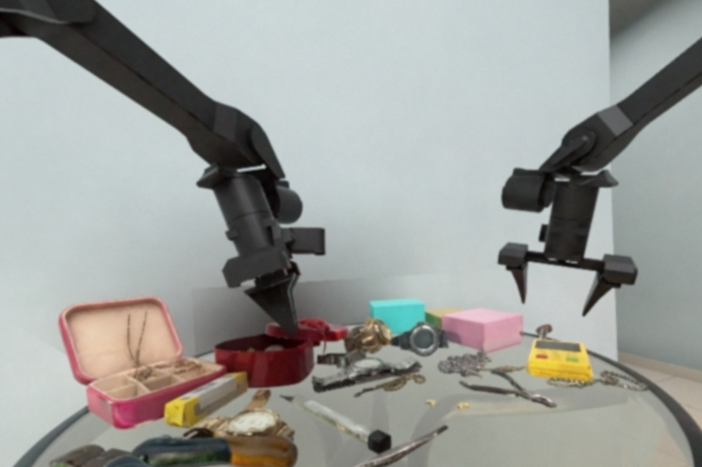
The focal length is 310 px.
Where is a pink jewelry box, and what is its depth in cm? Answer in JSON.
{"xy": [107, 332], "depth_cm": 40.3}
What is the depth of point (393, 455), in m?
0.23
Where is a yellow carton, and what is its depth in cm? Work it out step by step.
Pixel: (204, 403)
Edges: (200, 386), (213, 413)
Apparent span = √((213 − 200)² + (413 − 386)²) = 30 px
Real span ≈ 3.3 cm
Distance from the camera = focal length × real span ÷ apparent span = 310 × 3.3 ÷ 30 = 34.1 cm
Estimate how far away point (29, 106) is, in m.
0.55
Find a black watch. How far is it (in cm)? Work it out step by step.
Pixel: (422, 344)
Edges: (413, 326), (425, 356)
Apparent span = √((425 − 413)² + (356 − 326)²) = 32 px
Real span ≈ 4.9 cm
Distance from the camera = focal length × real span ÷ apparent span = 310 × 4.9 ÷ 32 = 47.5 cm
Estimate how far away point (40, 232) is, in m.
0.56
